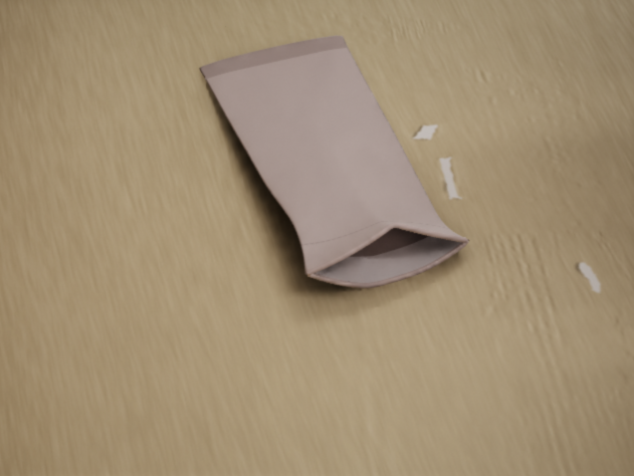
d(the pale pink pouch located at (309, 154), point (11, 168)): 14.9cm
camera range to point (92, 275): 84.7cm
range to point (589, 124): 92.0cm
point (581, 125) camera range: 92.0cm
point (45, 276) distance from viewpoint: 84.6cm
